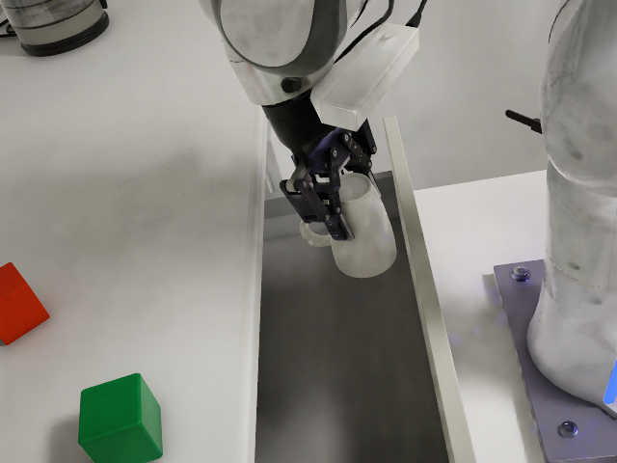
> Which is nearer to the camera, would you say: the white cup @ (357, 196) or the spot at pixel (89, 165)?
white cup @ (357, 196)
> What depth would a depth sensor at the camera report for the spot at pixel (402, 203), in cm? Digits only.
79.5
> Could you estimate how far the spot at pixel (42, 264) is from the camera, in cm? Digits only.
74.9
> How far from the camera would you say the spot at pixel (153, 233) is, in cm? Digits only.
74.8
